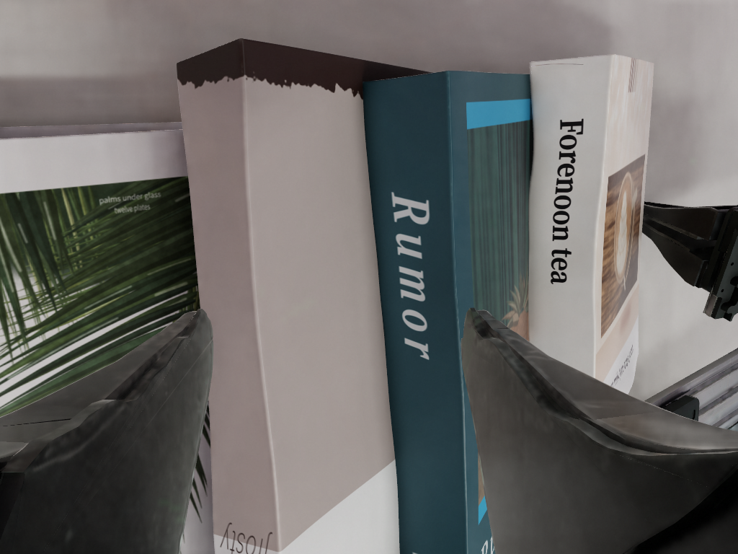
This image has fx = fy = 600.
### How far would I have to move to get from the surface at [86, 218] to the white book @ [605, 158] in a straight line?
~24.8 centimetres

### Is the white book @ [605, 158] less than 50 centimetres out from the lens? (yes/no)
yes

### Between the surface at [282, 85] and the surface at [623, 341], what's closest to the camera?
the surface at [282, 85]

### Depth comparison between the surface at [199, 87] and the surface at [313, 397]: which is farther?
the surface at [313, 397]

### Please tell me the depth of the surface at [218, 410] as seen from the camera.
~23.3 centimetres

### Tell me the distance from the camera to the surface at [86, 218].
~23.3 centimetres

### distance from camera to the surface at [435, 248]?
~25.9 centimetres

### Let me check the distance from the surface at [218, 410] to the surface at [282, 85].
~12.4 centimetres

